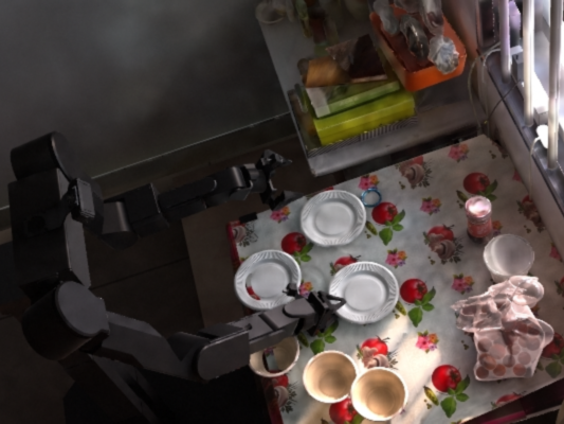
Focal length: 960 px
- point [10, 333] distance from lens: 3.51 meters
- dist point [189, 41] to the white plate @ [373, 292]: 1.21 meters
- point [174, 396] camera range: 2.95 meters
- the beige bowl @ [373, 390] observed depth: 2.34 meters
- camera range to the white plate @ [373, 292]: 2.48 meters
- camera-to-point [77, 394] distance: 3.02 meters
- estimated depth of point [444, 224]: 2.55 meters
